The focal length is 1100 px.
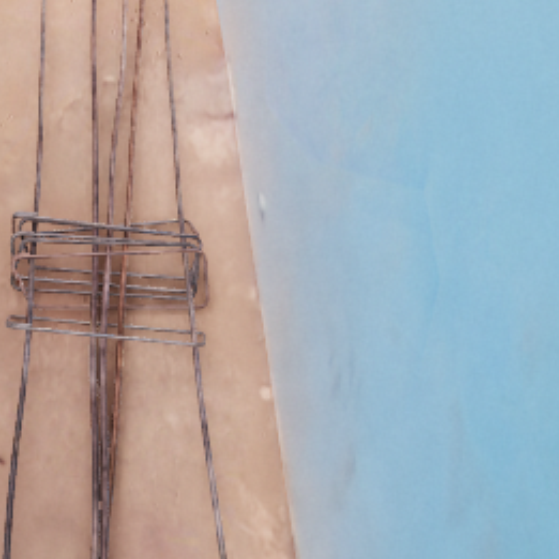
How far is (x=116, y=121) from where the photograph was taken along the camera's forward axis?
5.417 feet

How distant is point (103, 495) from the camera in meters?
1.221

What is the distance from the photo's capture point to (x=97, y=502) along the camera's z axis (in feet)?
3.980

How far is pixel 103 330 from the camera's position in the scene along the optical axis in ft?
4.521

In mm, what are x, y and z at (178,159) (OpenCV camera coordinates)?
(-150, -178, 1617)

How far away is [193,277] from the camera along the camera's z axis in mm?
1469

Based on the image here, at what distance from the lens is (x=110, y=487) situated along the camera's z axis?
1240 mm

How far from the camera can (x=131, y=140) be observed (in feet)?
5.368

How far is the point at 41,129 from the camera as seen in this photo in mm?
1600

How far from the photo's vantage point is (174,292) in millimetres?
1458

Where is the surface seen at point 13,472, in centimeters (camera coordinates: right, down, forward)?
(-28.7, 20.8, 117.7)
